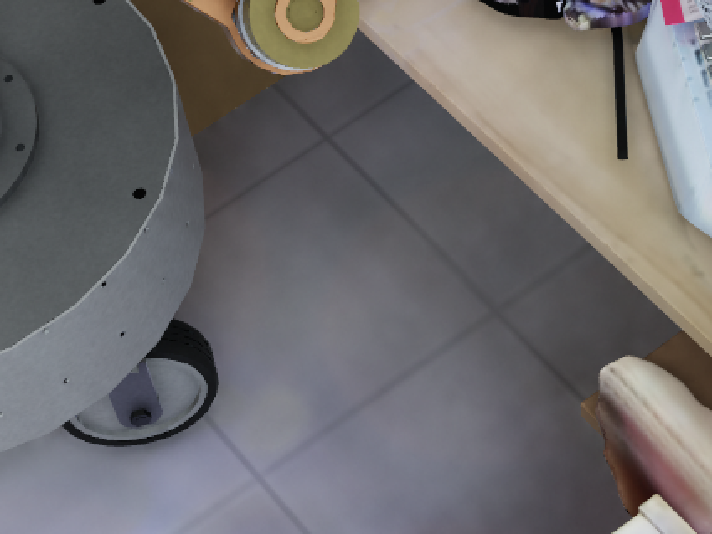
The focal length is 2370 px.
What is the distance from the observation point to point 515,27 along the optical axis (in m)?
1.709

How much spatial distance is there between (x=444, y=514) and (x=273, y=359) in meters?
0.259

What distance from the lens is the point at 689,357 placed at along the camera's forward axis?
5.540 ft

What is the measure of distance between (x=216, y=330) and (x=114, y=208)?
1.130ft

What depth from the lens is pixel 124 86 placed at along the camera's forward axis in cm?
223.3

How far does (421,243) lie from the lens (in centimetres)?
249.5

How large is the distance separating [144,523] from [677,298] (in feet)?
3.012

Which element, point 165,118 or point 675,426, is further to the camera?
point 165,118

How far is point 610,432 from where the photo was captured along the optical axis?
1643mm

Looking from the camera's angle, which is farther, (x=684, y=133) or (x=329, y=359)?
(x=329, y=359)

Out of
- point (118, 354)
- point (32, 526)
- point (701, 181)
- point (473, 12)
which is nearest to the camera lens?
point (701, 181)

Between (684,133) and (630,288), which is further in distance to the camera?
(630,288)

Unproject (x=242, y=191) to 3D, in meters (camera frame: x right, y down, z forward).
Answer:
(-0.123, -0.082, 2.566)

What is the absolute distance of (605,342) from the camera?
239.5 centimetres

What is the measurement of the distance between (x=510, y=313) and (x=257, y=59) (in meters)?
1.156

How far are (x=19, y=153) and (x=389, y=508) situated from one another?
50.0cm

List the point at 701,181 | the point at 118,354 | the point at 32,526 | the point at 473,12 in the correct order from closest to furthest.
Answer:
the point at 701,181 → the point at 473,12 → the point at 118,354 → the point at 32,526

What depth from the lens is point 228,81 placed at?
2596 millimetres

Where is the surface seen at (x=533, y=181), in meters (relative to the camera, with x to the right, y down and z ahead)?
(0.122, -0.059, 1.633)

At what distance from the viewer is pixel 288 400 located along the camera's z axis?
240.2cm

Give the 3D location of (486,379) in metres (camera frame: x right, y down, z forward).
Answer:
(0.131, 0.113, 2.388)

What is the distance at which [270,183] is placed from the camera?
2.567 m

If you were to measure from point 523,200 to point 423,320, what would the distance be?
0.593ft
